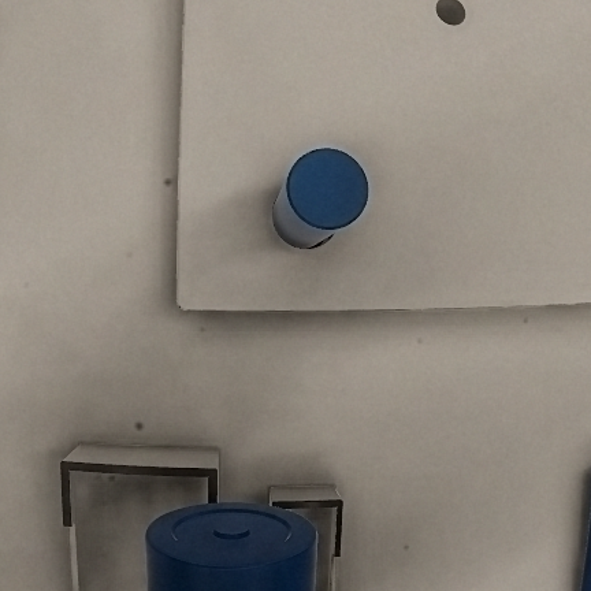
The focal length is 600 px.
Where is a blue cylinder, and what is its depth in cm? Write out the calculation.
Pixel: (320, 204)
Endpoints: (296, 161), (338, 231)
Span in pixels = sqrt((338 - 296)^2 + (231 - 161)^2) = 82 px
True span: about 1.5 cm
Depth = focal length * true span / span in pixels = 600 * 1.5 / 82 = 11.0 cm
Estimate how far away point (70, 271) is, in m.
0.162
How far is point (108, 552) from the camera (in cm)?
14.8
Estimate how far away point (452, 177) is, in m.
0.151
